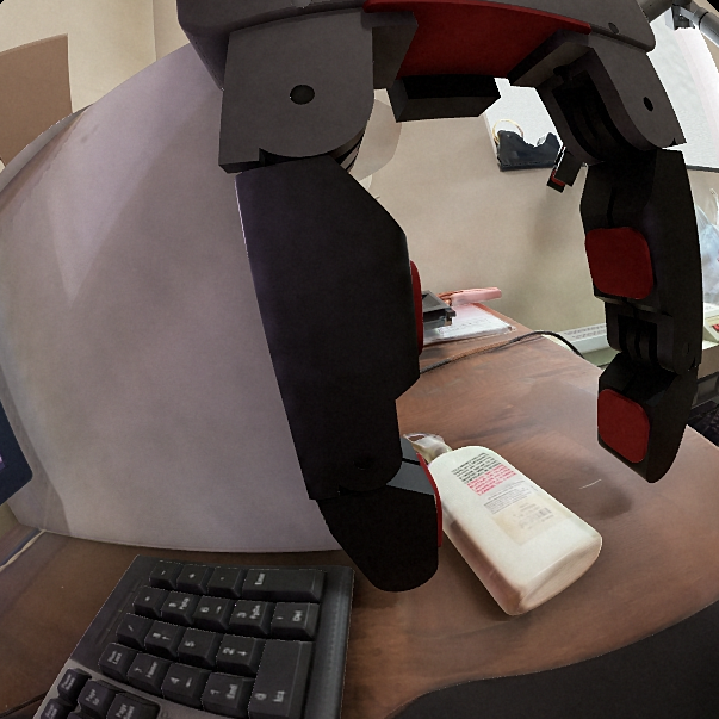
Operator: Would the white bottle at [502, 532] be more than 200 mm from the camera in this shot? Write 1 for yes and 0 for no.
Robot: 0
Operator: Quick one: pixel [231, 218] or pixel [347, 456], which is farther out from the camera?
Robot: pixel [231, 218]
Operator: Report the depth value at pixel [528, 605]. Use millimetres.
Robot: 99
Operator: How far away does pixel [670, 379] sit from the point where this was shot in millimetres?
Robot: 103
